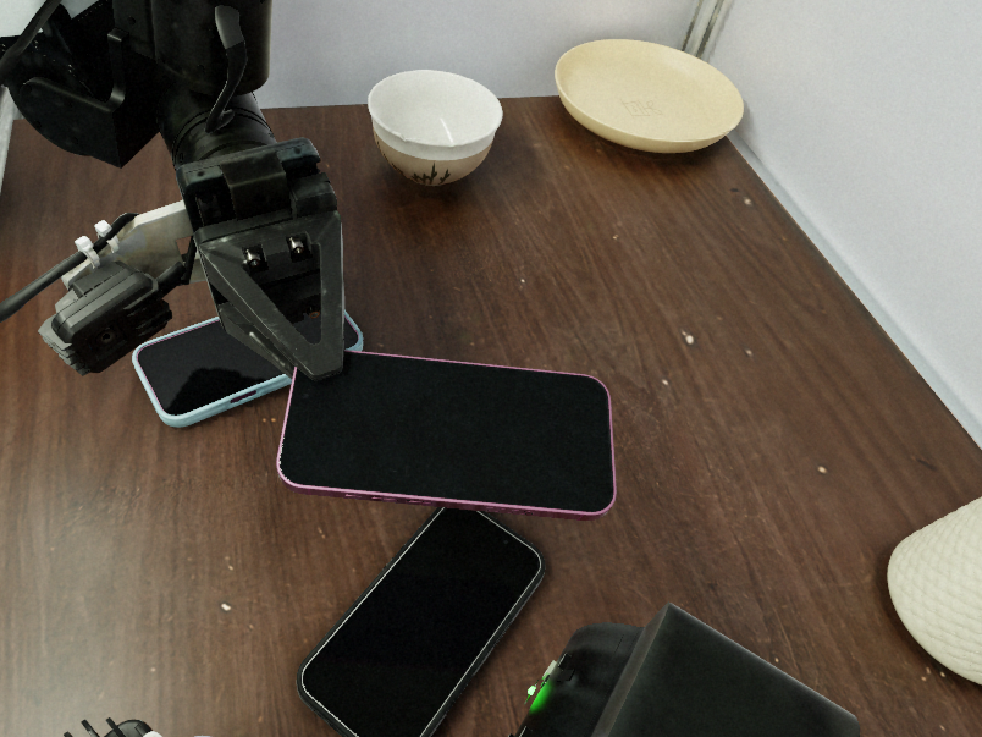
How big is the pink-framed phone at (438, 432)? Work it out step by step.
Real size: about 14.7 cm
Edges: (284, 418), (614, 449)
Apparent size = sqrt((614 - 284)^2 + (449 - 418)^2) = 331 px
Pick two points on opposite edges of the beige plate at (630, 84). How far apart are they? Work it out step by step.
Real size: about 19.8 cm
Edges: (554, 73), (740, 120)
Apparent size = sqrt((740 - 554)^2 + (120 - 73)^2) = 192 px
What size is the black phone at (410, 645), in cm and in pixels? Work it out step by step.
Real size: about 14.5 cm
Edges: (343, 724), (509, 531)
Apparent size = sqrt((509 - 343)^2 + (724 - 531)^2) = 255 px
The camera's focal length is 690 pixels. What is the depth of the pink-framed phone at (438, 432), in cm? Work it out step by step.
Distance = focal length * real size / apparent size = 690 * 14.7 / 331 = 30.6 cm
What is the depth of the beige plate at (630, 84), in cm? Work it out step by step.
Distance = focal length * real size / apparent size = 690 * 19.8 / 192 = 71.2 cm
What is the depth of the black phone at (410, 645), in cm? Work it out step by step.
Distance = focal length * real size / apparent size = 690 * 14.5 / 255 = 39.2 cm
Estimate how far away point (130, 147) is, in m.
0.380
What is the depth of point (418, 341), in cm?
52.2
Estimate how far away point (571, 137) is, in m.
0.703
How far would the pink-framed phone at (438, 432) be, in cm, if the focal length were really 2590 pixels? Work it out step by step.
Distance = focal length * real size / apparent size = 2590 * 14.7 / 331 = 115.0 cm
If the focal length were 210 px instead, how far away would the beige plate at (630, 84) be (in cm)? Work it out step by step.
Distance = focal length * real size / apparent size = 210 * 19.8 / 192 = 21.7 cm
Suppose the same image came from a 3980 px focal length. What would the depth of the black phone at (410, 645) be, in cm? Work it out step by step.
Distance = focal length * real size / apparent size = 3980 * 14.5 / 255 = 226.3 cm
